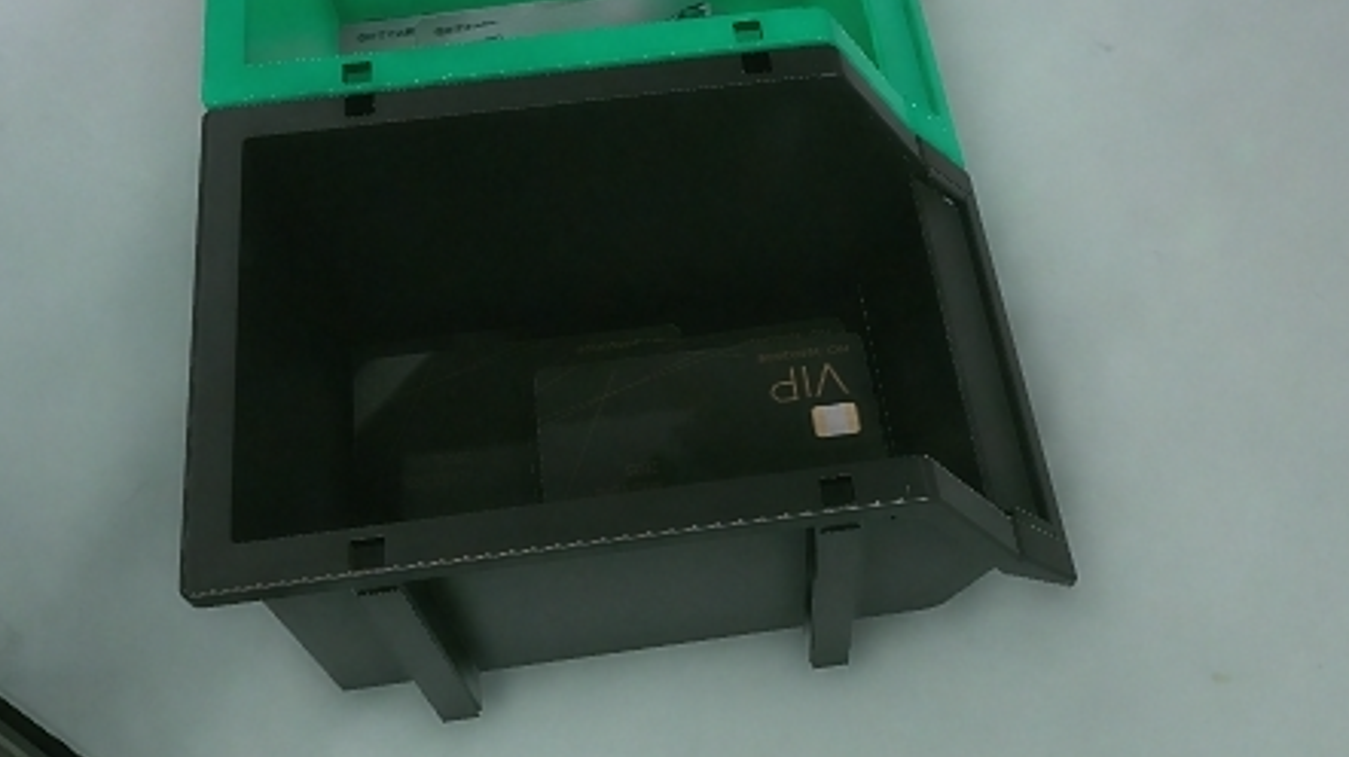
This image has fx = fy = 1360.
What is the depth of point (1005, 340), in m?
0.333
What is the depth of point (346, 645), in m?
0.301
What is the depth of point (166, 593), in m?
0.339
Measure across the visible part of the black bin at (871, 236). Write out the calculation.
Actual size ≈ 18.5 cm
Edges: (186, 430), (1013, 341)
Size in pixels = √((1013 − 186)² + (430 − 341)²) = 832 px
